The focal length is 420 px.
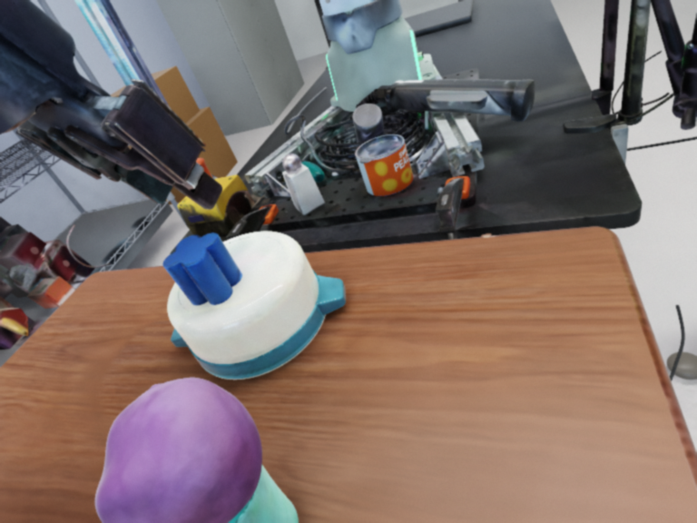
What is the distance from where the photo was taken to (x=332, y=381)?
30.5 centimetres

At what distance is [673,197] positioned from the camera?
1416mm

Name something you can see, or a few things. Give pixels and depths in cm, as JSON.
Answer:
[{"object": "blue flower-shaped block", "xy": [211, 271], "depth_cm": 29.9}, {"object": "coiled black cable", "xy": [339, 141], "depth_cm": 67.3}, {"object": "white block", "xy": [302, 177], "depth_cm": 54.8}, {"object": "dark grey slab", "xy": [449, 17], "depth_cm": 117.4}, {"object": "long black bar", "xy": [492, 101], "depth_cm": 53.8}, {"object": "purple lumpy ball", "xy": [152, 442], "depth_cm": 15.8}]

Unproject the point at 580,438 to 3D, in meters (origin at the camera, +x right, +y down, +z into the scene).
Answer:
(0.124, 0.095, 0.227)

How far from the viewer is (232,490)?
0.565 ft

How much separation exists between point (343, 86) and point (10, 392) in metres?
0.592

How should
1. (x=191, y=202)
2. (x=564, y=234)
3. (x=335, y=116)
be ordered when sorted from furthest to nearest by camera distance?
(x=335, y=116) → (x=191, y=202) → (x=564, y=234)

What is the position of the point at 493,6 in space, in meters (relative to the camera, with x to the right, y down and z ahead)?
(0.407, -0.717, 1.192)

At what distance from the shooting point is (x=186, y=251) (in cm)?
30.7

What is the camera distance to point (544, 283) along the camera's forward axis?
31.4cm

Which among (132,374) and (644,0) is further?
(644,0)

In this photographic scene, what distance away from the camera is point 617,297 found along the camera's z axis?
28.6 cm

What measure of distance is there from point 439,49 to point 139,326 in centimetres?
94.1

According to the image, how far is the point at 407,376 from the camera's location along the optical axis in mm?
289

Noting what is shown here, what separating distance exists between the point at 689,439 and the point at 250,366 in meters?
0.269

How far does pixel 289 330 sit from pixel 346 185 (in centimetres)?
32.6

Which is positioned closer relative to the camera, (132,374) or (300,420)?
(300,420)

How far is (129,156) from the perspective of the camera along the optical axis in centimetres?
27.5
